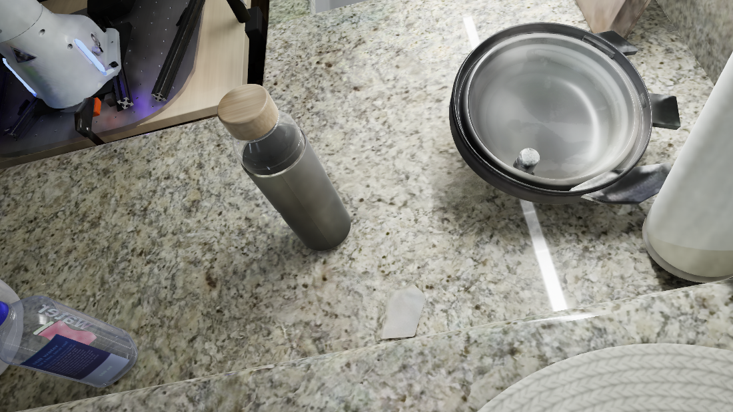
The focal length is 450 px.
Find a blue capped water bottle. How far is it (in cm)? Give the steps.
Pixel: (53, 340)
Edges: (2, 323), (137, 358)
Apparent size = √((137 − 2)² + (358 − 323)²) = 139 px
Actual size ≈ 14.8 cm
Distance = focal length × actual size / apparent size = 450 × 14.8 / 139 = 47.9 cm
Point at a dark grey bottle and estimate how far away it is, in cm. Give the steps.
Pixel: (311, 206)
Edges: (268, 200), (323, 168)
Apparent size = √((323 − 268)² + (200 − 168)²) = 64 px
Actual size ≈ 6.9 cm
Distance = focal length × actual size / apparent size = 450 × 6.9 / 64 = 48.5 cm
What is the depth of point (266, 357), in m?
0.531
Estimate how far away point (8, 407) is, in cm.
56.1
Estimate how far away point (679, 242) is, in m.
0.447
